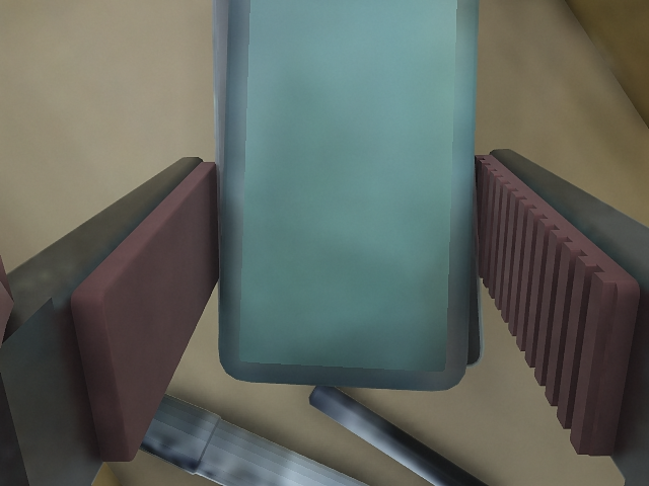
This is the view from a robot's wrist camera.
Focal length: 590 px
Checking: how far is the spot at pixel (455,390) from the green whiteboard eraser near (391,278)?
They're about 12.3 cm apart.
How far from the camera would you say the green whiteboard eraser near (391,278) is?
9.5 cm.
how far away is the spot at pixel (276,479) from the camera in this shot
It's 18.9 cm away.
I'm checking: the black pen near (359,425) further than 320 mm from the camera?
no
